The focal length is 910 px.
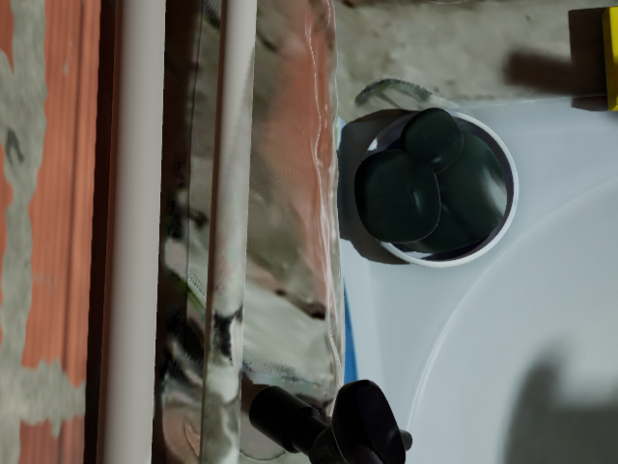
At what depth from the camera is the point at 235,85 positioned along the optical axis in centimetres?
49.6

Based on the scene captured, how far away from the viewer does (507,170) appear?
661 mm

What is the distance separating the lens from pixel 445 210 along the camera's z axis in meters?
0.656

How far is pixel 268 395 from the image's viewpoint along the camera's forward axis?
1.581 feet

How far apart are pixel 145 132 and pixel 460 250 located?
0.324 metres

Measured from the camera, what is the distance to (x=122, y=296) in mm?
395

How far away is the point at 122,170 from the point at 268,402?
0.150 metres

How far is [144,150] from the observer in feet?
1.346

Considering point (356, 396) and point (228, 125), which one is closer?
point (356, 396)

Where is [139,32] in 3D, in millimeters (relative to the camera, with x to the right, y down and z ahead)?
(-78, -92, 420)

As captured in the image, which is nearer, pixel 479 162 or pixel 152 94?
pixel 152 94

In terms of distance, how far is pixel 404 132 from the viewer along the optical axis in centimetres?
64.4

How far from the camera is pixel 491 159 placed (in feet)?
2.160

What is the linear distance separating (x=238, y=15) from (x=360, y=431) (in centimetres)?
23.8

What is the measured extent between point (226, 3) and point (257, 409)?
0.224 metres

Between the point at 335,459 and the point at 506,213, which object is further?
the point at 506,213

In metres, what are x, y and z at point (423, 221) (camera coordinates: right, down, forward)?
(0.080, -0.007, 0.639)
